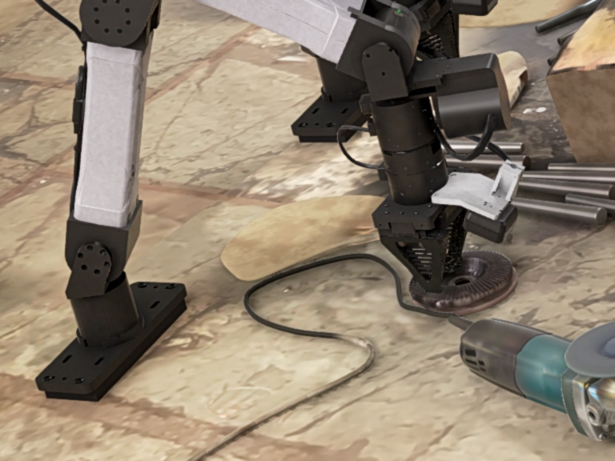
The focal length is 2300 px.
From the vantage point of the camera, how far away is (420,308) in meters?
2.260

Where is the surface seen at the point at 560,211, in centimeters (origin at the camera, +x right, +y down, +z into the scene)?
(26.2, -1.9, 237.9)

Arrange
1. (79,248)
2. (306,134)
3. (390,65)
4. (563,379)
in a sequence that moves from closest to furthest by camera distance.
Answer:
(563,379)
(390,65)
(79,248)
(306,134)

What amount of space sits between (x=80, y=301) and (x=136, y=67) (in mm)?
267

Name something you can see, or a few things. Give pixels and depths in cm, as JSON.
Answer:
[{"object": "flat beige sheet", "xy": [259, 257], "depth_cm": 246.8}, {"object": "angle grinder", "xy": [552, 382], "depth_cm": 201.1}, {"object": "power cord", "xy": [345, 338], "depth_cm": 225.9}, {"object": "tapered metal rod", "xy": [568, 213], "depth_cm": 237.2}]

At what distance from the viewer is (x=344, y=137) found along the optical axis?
8.819 ft

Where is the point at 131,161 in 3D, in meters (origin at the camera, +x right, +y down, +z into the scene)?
(-0.170, -0.067, 2.228)

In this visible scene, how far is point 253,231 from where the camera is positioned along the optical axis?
8.293 ft

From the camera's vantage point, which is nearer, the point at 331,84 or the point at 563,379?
the point at 563,379

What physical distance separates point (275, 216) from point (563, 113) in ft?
1.124

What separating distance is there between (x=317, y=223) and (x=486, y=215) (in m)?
0.385

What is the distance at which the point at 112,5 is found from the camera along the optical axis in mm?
2125

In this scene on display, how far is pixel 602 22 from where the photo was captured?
2.463 m

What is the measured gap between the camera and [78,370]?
2.287 meters

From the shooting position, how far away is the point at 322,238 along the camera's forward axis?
8.109 ft

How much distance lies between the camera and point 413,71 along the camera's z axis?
216.0 centimetres

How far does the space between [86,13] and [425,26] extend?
1.560ft

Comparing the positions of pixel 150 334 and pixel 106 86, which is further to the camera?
pixel 150 334
